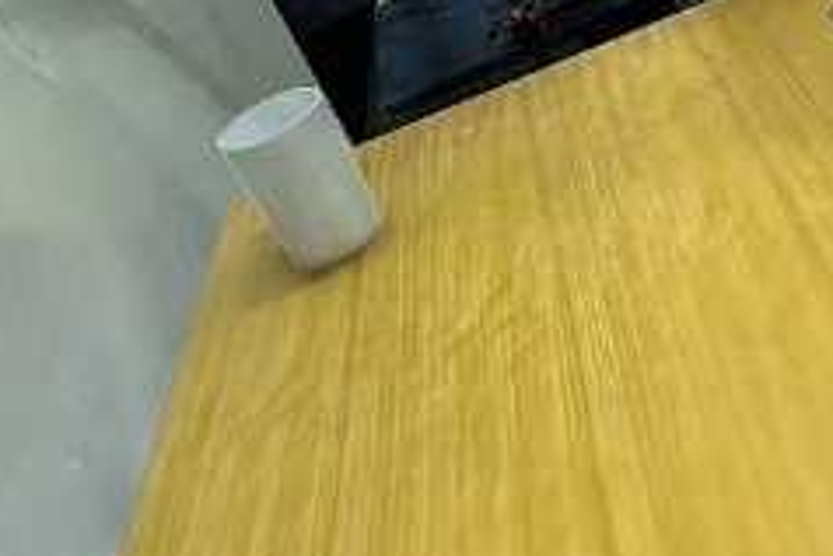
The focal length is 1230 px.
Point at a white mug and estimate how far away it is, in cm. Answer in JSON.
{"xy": [330, 218], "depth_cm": 97.1}
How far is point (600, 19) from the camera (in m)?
1.337
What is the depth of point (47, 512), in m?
1.010
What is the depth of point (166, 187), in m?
1.517
